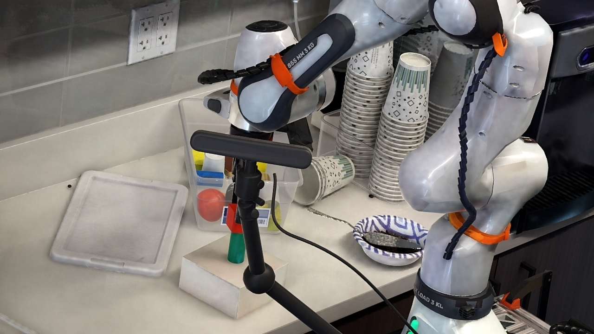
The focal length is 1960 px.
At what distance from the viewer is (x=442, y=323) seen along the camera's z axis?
10.290 ft

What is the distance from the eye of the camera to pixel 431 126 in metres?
3.776

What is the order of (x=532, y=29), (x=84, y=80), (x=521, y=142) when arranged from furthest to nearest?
(x=84, y=80), (x=521, y=142), (x=532, y=29)

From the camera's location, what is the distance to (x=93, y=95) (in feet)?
11.995

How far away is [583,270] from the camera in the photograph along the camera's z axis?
400.1 cm

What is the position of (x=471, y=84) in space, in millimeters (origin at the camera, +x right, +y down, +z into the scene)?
(256, -121, 2869)

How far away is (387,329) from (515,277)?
1.182 feet

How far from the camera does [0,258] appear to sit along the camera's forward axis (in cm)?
340.3

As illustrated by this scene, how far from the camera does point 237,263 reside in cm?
336.5

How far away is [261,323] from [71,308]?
0.322 m

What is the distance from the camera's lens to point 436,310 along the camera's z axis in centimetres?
313.6

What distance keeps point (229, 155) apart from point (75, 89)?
916mm

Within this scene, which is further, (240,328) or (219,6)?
(219,6)

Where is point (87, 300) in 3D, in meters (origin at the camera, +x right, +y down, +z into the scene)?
(-0.356, 0.227, 3.318)

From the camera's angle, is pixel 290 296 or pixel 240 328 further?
pixel 240 328

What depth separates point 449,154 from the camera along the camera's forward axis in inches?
117.86

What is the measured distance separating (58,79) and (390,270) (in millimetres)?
700

